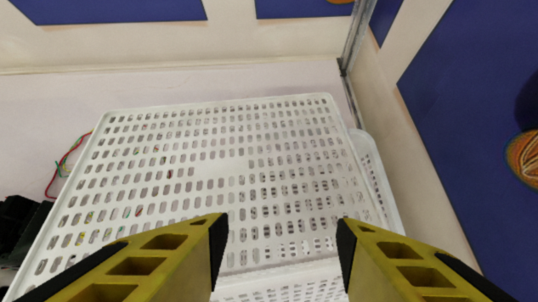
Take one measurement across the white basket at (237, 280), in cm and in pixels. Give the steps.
Real size ≈ 28.0 cm
Edges: (52, 206), (381, 206)
Size in pixels = 381 - 52 = 329 px
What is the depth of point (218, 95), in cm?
56.4
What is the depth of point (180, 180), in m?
0.188
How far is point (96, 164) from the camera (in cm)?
19.5
